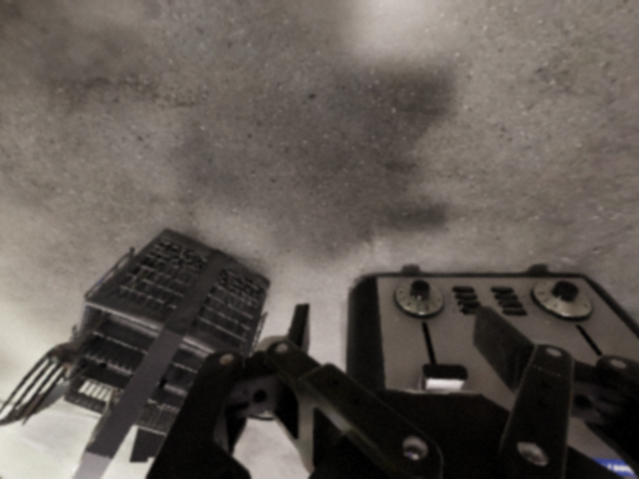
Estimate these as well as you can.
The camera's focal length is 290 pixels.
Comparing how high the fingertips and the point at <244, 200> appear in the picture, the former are lower.
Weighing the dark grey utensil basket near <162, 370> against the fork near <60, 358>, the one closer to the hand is the dark grey utensil basket.
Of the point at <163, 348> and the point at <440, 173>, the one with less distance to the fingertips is the point at <440, 173>.
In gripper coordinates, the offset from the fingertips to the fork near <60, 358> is 27.1cm left, 8.5cm down and 7.3cm forward.
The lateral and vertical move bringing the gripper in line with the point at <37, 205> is 36.8cm left and 3.7cm up.
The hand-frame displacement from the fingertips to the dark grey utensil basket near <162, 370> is 16.7cm left, 7.8cm down and 4.9cm forward.
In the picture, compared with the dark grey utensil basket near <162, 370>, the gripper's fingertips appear higher.
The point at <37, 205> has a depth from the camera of 33.5cm.
